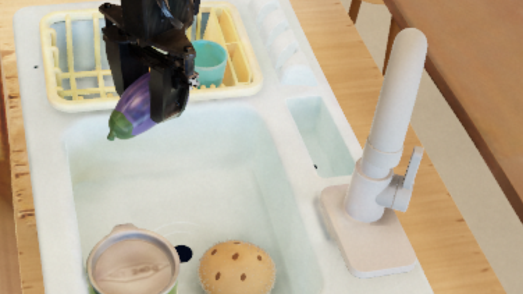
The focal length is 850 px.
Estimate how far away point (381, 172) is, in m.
0.593
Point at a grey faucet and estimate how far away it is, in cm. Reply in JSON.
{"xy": [369, 184], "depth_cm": 59.8}
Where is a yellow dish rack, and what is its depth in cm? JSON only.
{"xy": [86, 105], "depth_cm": 69.0}
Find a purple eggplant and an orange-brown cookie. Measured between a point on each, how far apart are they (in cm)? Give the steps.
Purple eggplant: at (138, 102), depth: about 62.2 cm
Orange-brown cookie: at (230, 264), depth: about 62.9 cm
Gap in the image plane: about 13.6 cm
Depth gap = 62.9 - 62.2 = 0.7 cm
Straight-line distance = sqrt(gap in the image plane^2 + depth gap^2) = sqrt(13.6^2 + 0.7^2) = 13.6 cm
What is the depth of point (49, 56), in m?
0.728
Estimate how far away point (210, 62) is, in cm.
74.9
